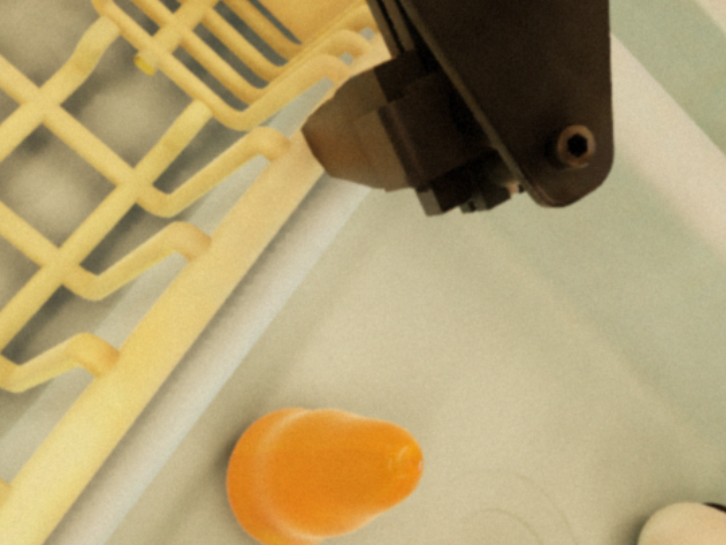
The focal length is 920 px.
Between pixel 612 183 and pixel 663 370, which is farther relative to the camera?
pixel 663 370

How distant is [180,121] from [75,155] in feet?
0.086

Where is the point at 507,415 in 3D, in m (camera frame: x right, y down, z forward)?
(0.040, 0.039, 0.252)

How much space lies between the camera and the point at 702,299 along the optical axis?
0.239m

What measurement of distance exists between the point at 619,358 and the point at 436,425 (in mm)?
68

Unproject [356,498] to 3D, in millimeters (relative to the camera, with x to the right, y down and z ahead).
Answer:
(-1, 43, 174)

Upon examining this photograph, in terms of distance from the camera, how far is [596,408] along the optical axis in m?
0.268

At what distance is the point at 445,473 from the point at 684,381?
8.1cm

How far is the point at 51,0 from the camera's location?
0.215m

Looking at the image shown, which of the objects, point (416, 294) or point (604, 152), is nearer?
point (604, 152)

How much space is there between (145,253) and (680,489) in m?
0.190

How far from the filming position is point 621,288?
0.252m

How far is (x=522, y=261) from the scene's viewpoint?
26.5 centimetres

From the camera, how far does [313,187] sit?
0.173 meters

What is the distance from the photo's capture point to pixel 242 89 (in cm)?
20.8

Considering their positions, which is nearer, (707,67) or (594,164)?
(594,164)

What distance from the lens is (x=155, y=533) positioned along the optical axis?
0.657ft
